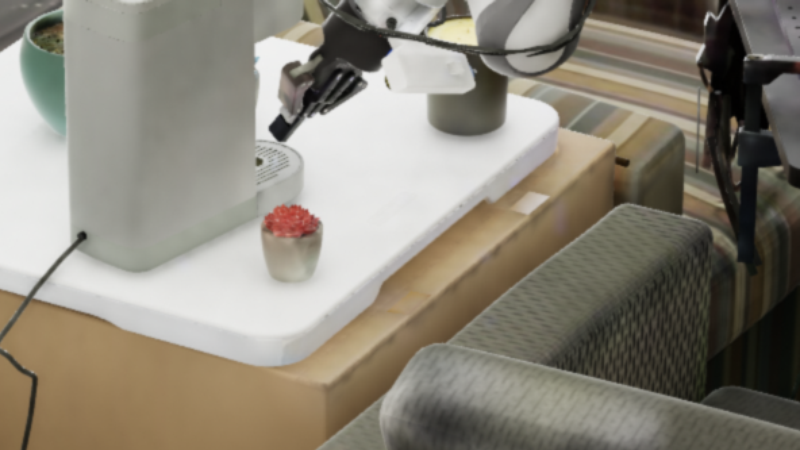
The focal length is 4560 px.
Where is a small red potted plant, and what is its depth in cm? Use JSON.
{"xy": [295, 238], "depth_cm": 444.8}
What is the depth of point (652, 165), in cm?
486.7
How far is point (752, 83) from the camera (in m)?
4.70
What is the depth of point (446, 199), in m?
4.63
